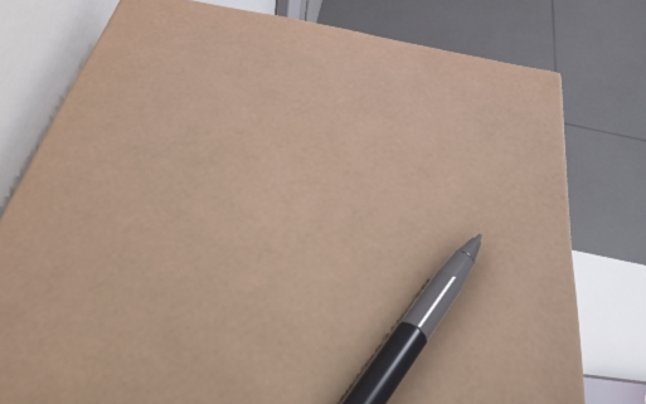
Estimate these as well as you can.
### Say the depth of the surface at <71, 199>. A rough figure will do. Use a full sentence.
Measured from the camera, the surface at <71, 199> is 0.20m away.

### Say the depth of the surface at <226, 135>. A rough figure will do. Use a full sentence.
Measured from the camera, the surface at <226, 135> is 0.22m away.

### Say the depth of the surface at <22, 366>. A rough figure will do. Use a full sentence.
Measured from the camera, the surface at <22, 366> is 0.17m away.

### Say the depth of the surface at <357, 327>. A rough figure will do. Use a full sentence.
Measured from the camera, the surface at <357, 327> is 0.19m away.

### Say the depth of the surface at <636, 329>. A rough figure will do. Use a full sentence.
Measured from the camera, the surface at <636, 329> is 0.36m away.

